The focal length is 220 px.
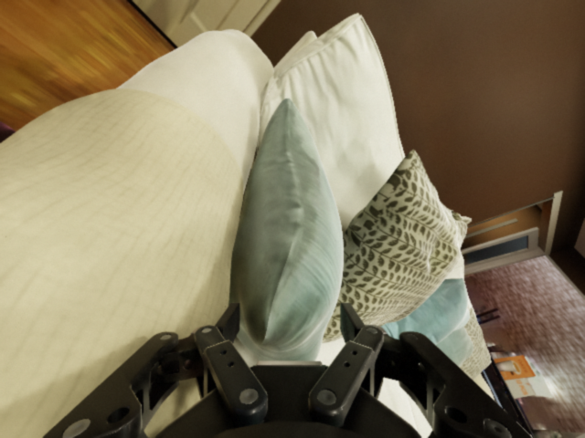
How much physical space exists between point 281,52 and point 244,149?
1.518 metres

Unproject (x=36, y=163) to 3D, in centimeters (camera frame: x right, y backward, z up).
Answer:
(-14.9, -12.6, 3.2)

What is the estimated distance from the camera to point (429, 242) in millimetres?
457

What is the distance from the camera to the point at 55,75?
2.539 feet

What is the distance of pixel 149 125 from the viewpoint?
18.0 cm

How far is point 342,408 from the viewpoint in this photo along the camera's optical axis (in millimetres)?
67

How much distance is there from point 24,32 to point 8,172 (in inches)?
46.78

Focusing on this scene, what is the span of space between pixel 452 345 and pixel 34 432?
4.986 ft

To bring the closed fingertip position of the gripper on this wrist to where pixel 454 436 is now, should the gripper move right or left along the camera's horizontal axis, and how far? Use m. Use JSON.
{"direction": "right", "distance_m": 0.050}

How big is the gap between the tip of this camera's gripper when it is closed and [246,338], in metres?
0.198

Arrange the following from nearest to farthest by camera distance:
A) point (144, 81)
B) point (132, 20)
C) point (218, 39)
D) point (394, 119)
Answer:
point (144, 81)
point (218, 39)
point (394, 119)
point (132, 20)

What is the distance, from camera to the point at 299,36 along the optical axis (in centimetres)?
137.9

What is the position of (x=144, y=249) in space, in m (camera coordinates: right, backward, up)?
(-0.089, -0.131, -0.018)

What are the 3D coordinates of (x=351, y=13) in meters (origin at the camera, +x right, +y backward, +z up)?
(0.355, -1.302, 1.240)

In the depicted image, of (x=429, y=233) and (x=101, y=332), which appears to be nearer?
(x=101, y=332)

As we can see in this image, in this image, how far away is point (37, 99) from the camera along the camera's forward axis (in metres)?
0.699

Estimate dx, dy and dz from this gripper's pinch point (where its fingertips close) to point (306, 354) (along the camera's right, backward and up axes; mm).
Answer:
(21, -127, -115)

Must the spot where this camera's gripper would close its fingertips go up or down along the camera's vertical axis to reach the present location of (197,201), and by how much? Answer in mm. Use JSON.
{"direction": "up", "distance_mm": 88}

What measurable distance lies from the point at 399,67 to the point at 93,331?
6.541ft

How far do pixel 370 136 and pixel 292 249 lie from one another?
1.327 feet

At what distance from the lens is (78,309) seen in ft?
0.325

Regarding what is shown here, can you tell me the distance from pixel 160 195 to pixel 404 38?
1.880 metres

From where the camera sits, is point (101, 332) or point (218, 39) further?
point (218, 39)

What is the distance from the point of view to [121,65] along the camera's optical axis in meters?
1.024

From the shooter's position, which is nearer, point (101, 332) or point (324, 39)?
point (101, 332)

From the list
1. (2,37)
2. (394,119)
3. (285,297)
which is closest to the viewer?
(285,297)

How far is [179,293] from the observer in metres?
0.141
